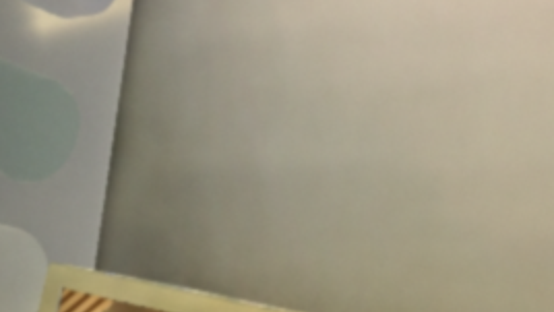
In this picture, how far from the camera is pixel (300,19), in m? Around 0.215m
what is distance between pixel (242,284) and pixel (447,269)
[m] Around 0.053m
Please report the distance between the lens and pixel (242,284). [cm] Around 20.1cm
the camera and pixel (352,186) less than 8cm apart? No
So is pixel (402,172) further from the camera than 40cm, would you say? No
